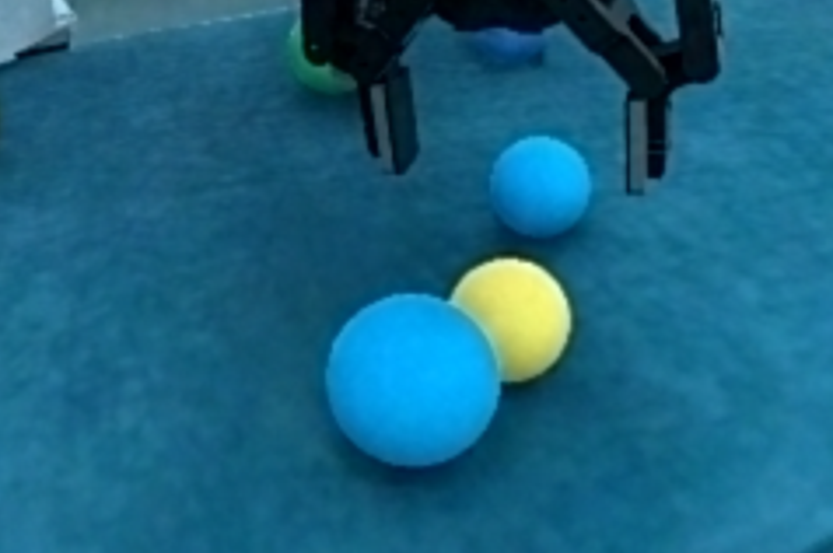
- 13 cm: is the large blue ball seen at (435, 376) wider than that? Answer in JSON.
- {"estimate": false}
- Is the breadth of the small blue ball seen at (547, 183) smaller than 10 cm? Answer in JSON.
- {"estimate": true}
